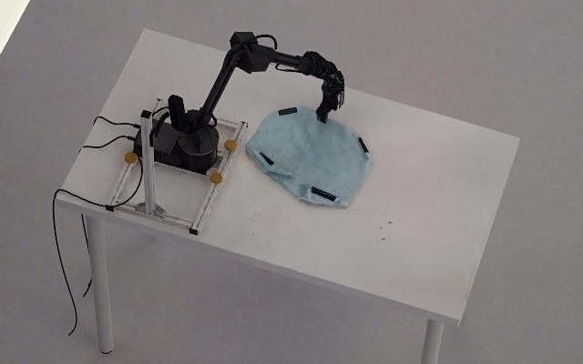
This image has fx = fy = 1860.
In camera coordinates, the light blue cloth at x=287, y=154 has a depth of 450 centimeters.
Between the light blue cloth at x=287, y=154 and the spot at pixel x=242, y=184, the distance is 14 centimeters.
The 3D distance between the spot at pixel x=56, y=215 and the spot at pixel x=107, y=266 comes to 23 centimeters.
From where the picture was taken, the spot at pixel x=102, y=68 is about 560 centimeters away.
